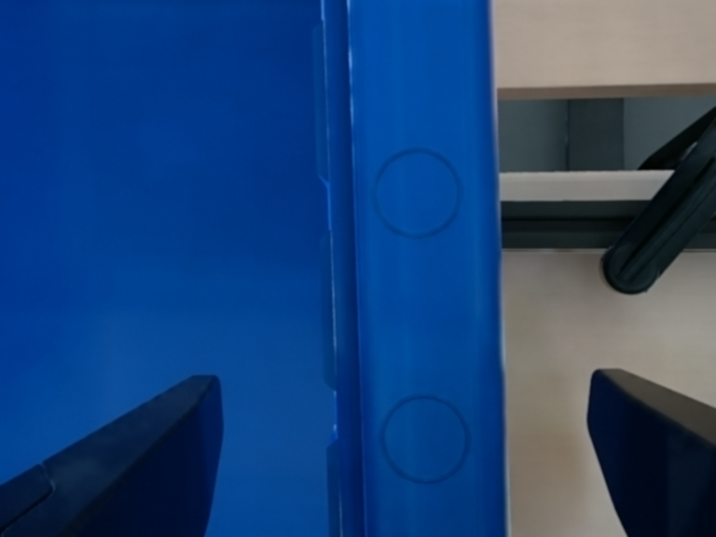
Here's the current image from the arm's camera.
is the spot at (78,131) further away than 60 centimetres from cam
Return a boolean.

false

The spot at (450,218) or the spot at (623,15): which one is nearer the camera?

From the camera's viewpoint, the closer of the spot at (450,218) and the spot at (623,15) is the spot at (450,218).

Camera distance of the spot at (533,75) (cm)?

The spot at (533,75) has a depth from the camera of 31.6 centimetres.

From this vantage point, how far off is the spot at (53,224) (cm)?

Relative to the camera, the spot at (53,224) sits at a depth of 30.8 centimetres.

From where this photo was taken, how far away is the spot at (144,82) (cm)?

Seen from the camera, the spot at (144,82) lies at a depth of 30.2 centimetres.

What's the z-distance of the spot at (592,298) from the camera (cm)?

The distance from the camera to the spot at (592,298) is 30.2 centimetres.

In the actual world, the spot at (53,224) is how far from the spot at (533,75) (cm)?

The direct distance between the spot at (53,224) and the spot at (533,75) works out to 22.0 centimetres.

